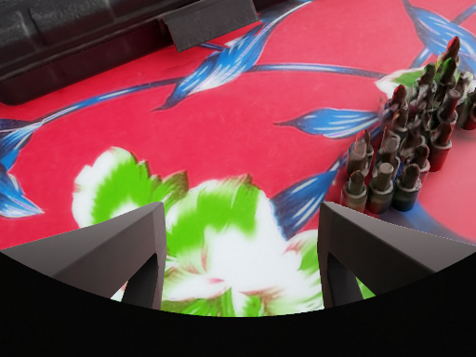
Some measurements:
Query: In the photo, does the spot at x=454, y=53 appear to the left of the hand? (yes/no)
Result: No
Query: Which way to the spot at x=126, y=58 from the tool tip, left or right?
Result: Confirmed: left.
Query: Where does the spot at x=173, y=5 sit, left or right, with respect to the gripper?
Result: The spot at x=173, y=5? left.
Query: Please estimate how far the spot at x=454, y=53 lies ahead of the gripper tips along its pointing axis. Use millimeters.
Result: Looks like 142 millimeters.
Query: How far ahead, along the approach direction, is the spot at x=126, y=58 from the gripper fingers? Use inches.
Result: 7.2 inches along the approach axis.
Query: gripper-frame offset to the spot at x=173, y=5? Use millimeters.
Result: It's 36 millimeters to the left, 28 millimeters up and 181 millimeters forward in the gripper's frame.
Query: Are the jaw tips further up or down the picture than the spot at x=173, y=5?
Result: In the picture, the jaw tips appear further down.
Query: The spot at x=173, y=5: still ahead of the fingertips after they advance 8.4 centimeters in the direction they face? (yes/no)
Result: Yes
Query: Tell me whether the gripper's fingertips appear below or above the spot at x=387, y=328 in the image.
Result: In the image, the gripper's fingertips are above the spot at x=387, y=328.
